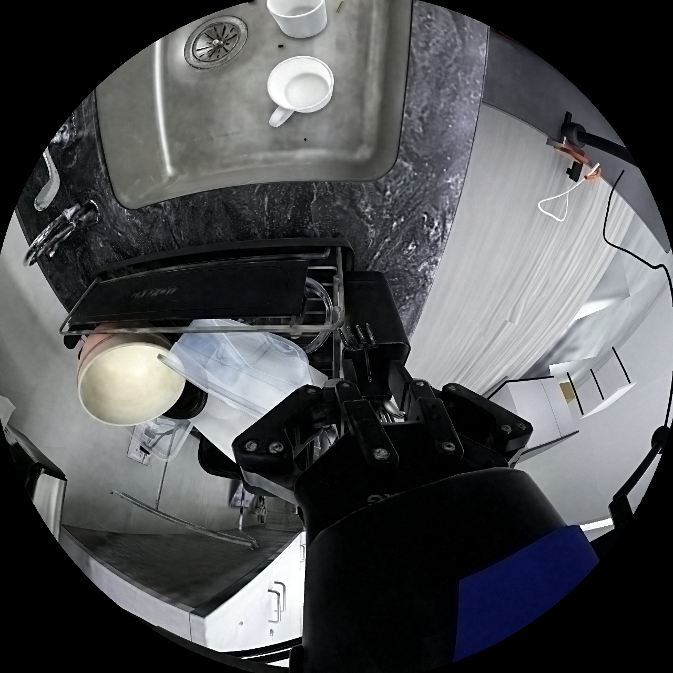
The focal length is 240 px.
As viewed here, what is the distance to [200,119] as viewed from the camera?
0.23 meters

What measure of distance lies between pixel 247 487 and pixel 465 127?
34.8 cm

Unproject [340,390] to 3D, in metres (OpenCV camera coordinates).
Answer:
(0.002, 0.028, 0.119)

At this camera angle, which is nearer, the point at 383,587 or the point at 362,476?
the point at 383,587

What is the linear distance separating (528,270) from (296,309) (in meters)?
1.75

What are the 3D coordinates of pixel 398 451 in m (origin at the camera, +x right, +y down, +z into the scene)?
(0.023, 0.043, 0.080)

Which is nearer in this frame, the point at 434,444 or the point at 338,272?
the point at 434,444

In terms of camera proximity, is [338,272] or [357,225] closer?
[338,272]

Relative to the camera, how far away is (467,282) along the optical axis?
4.401 ft

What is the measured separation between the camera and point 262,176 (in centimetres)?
24.6

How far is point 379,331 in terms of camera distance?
0.20 meters

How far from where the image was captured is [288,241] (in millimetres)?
255

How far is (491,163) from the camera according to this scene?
0.77 m

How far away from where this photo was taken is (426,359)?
6.488 ft

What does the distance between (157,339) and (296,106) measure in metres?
0.37

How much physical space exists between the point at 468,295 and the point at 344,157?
141.9cm

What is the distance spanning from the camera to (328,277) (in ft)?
1.00
